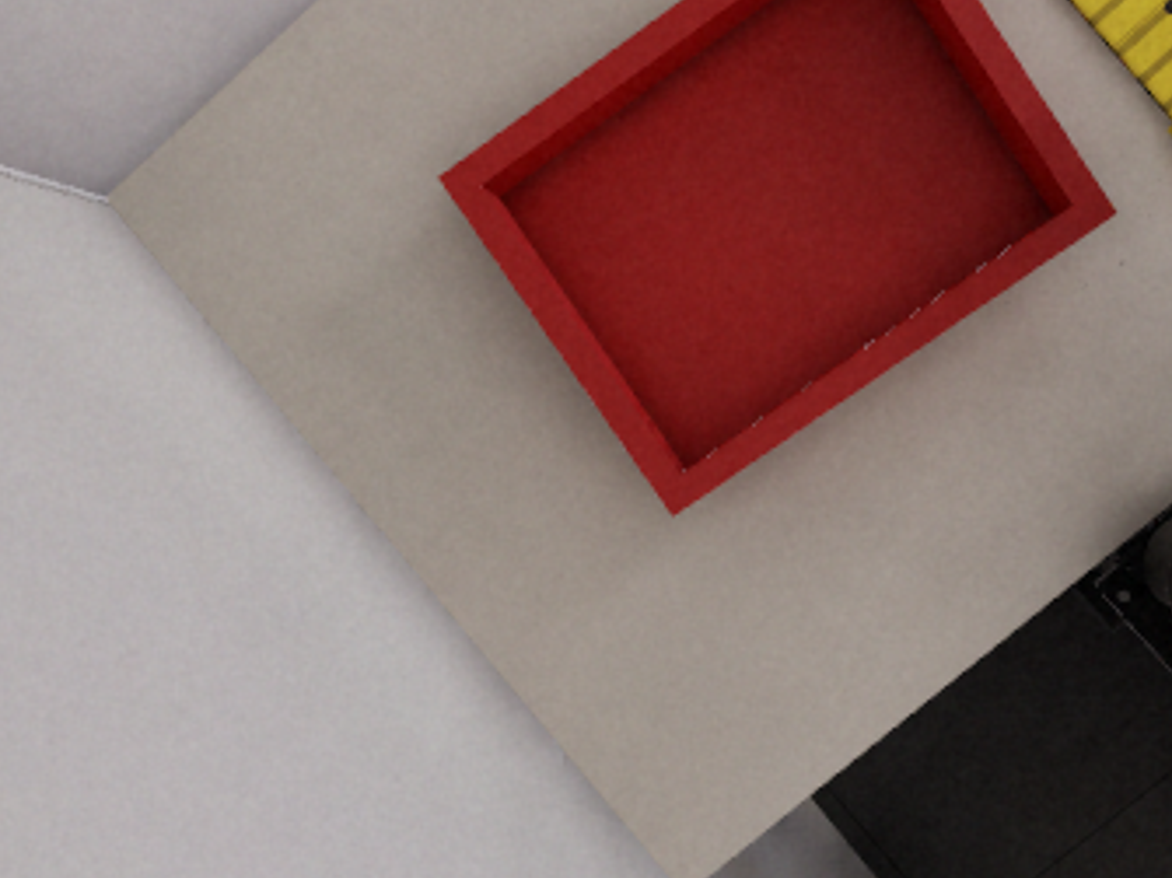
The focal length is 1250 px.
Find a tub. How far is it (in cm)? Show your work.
Position in the image: (708, 152)
Opposite edges: (552, 342), (1000, 33)
Apparent span = sqrt((1000 - 552)^2 + (342 - 33)^2) = 544 px
Physical span: about 37.2 cm
Depth = focal length * physical span / apparent span = 1250 * 37.2 / 544 = 85.5 cm
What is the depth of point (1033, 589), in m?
0.95
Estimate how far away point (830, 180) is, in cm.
91.9
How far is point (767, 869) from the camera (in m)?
1.27
